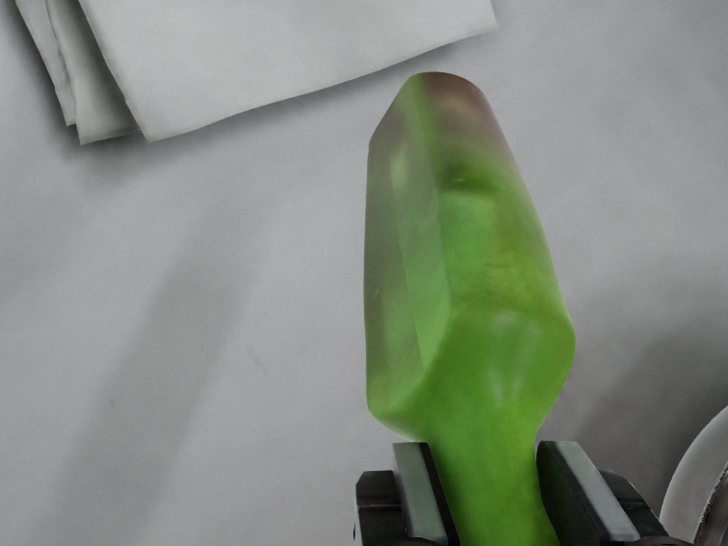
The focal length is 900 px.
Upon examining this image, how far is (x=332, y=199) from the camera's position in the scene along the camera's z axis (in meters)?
0.320

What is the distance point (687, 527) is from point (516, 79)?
17.1cm

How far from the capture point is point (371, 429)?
1.096 feet

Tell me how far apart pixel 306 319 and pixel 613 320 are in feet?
0.413

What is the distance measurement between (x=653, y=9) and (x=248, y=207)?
0.578 feet

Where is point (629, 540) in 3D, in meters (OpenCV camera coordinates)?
(0.037, 0.038, 0.129)

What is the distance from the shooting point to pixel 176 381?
0.309 meters

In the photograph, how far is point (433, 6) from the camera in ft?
0.984

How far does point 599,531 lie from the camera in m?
0.130

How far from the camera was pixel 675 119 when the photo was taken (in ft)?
1.186

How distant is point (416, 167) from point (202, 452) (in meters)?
0.163

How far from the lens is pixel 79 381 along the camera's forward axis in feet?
0.981

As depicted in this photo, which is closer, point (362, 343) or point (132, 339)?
point (132, 339)

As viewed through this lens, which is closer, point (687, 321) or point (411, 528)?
point (411, 528)

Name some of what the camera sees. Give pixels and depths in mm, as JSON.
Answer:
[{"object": "round metal container", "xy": [692, 492], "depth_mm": 325}]

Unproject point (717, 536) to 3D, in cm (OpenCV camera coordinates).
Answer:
(11.2, 8.4, 29.2)

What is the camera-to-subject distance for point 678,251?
0.368m

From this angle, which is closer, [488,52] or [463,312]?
[463,312]
